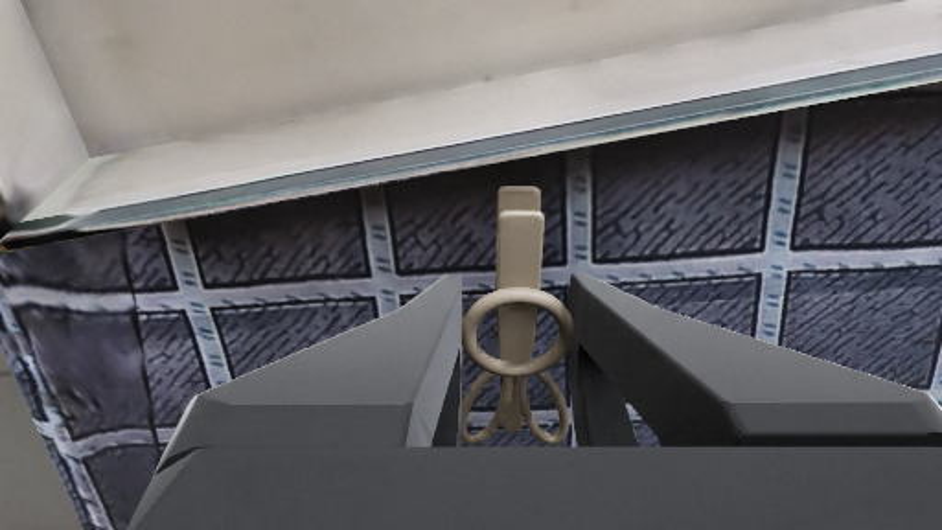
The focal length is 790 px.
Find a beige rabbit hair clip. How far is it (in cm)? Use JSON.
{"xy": [521, 203], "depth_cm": 12.9}
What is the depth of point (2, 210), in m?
0.13
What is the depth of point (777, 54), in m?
0.13
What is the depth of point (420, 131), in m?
0.13
